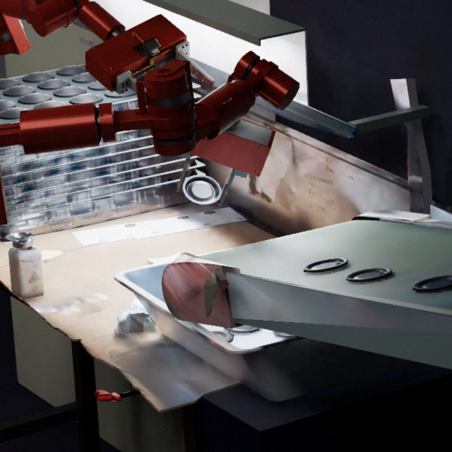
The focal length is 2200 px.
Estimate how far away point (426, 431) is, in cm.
354.2
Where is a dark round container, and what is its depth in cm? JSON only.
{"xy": [211, 194], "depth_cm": 371.5}
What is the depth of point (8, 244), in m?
4.274
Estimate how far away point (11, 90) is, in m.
4.410
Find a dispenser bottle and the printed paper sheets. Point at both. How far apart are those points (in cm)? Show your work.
Dispenser bottle: at (20, 265), depth ≈ 394.6 cm
Printed paper sheets: at (164, 224), depth ≈ 431.6 cm
Difference across the image ≈ 28.1 cm
Depth difference = 431.6 - 394.6 = 37.0 cm
Total distance = sqrt(difference across the image^2 + depth difference^2) = sqrt(28.1^2 + 37.0^2) = 46.5 cm
